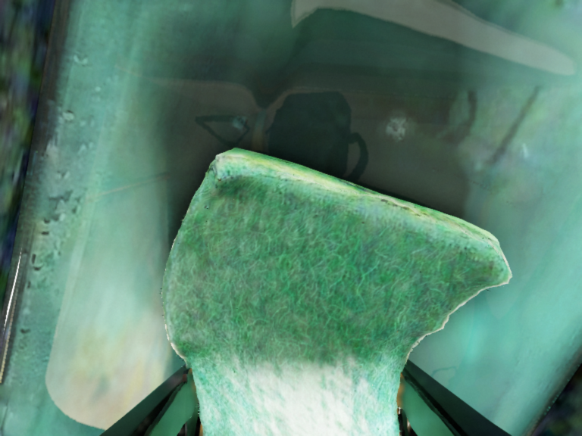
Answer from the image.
Input: how far the green wavy sponge located at x=332, y=291 from pixel x=132, y=50
Output: 7.5 centimetres
Input: What's the z-distance of the green wavy sponge located at x=332, y=291 from the camera?
Output: 6.7 centimetres
Input: I'd like the distance from the camera to pixel x=555, y=195.
Output: 8.5 centimetres
Input: Say the depth of pixel x=311, y=305.
Output: 6.7 centimetres
Input: How far do you reckon pixel x=439, y=408 is from pixel x=555, y=195?
Output: 6.6 centimetres
